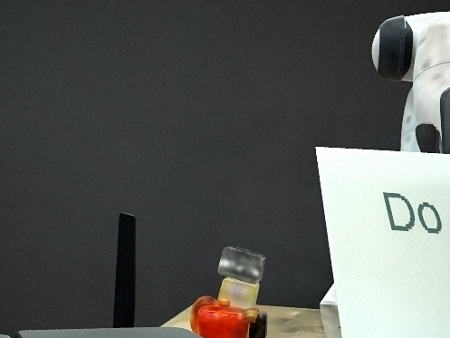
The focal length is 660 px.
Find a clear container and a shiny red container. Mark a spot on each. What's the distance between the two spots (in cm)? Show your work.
Clear container: at (234, 263), depth ≈ 169.1 cm
Shiny red container: at (205, 312), depth ≈ 158.6 cm
Offset in the image plane ≈ 13.6 cm
Depth offset = 169.1 - 158.6 = 10.5 cm
Total distance = √(offset in the image plane² + depth offset²) = √(13.6² + 10.5²) = 17.2 cm
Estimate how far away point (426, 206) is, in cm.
52.8
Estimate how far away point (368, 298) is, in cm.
48.5
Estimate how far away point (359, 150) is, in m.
0.552
